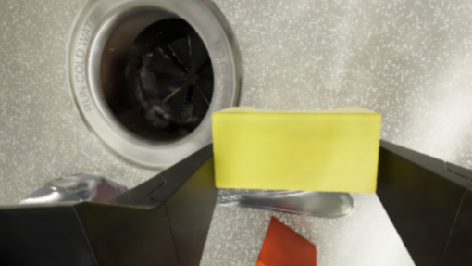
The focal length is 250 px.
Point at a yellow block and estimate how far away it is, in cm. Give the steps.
Position in the image: (258, 141)
Edges: (213, 148), (378, 150)
Size in pixels = sqrt((378 - 213)**2 + (150 - 148)**2) = 165 px
Real size ~ 5.9 cm
Distance = focal length * real size / size in pixels = 250 * 5.9 / 165 = 8.9 cm
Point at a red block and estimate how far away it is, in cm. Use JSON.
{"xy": [278, 257], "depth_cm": 12.5}
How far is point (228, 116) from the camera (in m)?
0.089
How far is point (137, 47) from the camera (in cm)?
19.3
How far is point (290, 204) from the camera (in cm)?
14.8
